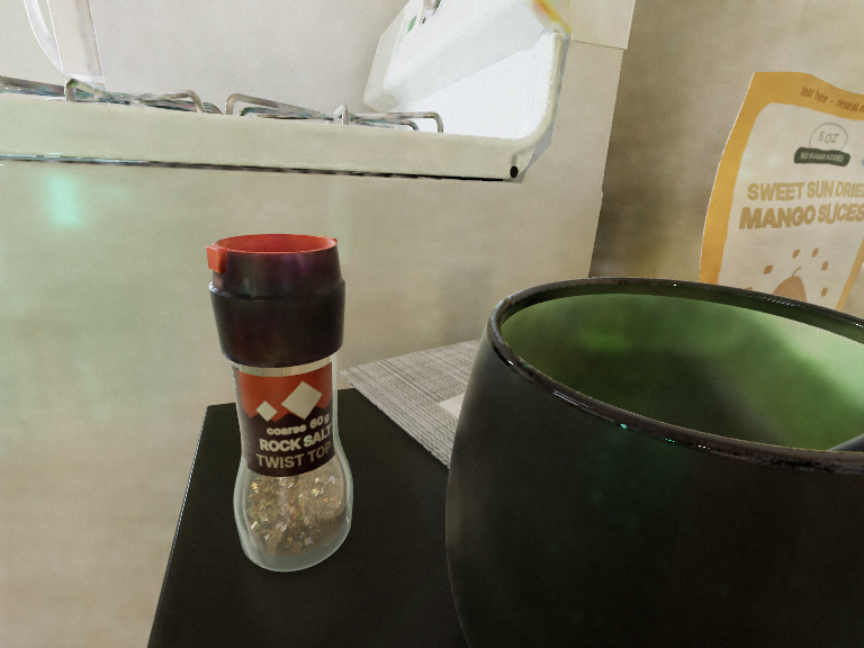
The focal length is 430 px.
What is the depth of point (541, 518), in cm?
7.2
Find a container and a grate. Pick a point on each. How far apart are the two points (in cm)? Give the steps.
Container: at (255, 281), depth ≈ 12.0 cm
Grate: at (384, 117), depth ≈ 47.7 cm
Difference across the image ≈ 21.9 cm
Depth difference = 47.7 − 12.0 = 35.7 cm
Distance = √(difference across the image² + depth difference²) = √(21.9² + 35.7²) = 41.9 cm
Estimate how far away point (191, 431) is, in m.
0.391
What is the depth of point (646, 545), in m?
0.062
